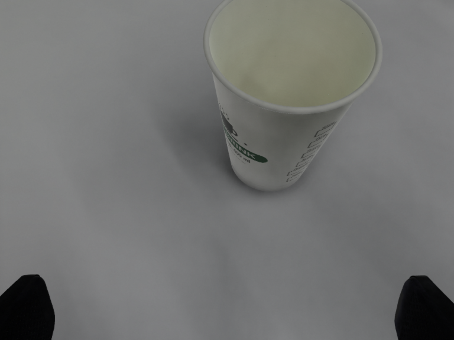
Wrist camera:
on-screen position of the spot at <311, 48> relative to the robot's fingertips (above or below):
above
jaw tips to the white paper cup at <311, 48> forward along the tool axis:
6.3 inches
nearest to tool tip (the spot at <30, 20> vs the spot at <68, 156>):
the spot at <68, 156>
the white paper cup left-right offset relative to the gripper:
right by 2.1 inches
